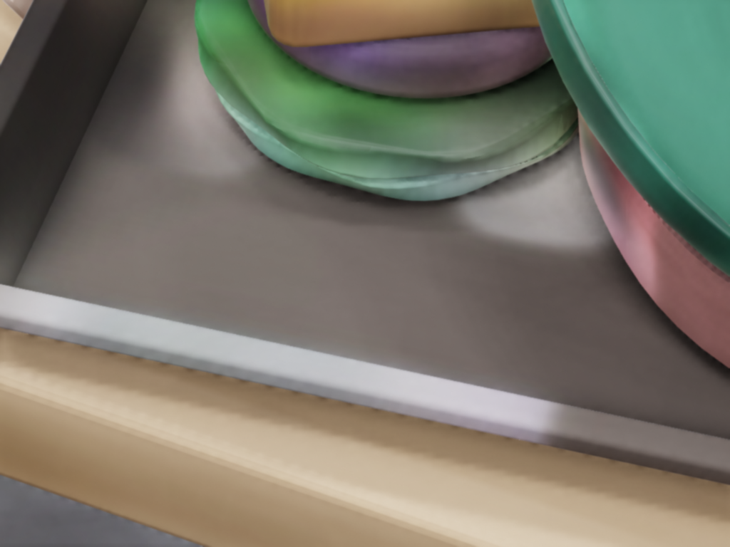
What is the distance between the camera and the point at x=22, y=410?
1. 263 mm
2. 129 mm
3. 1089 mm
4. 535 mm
4.
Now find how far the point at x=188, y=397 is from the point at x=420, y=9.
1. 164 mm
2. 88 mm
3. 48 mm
2.
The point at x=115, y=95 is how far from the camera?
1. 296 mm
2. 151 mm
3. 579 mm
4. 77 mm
3.
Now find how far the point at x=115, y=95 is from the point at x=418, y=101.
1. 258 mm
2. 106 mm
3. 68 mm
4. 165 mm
3.
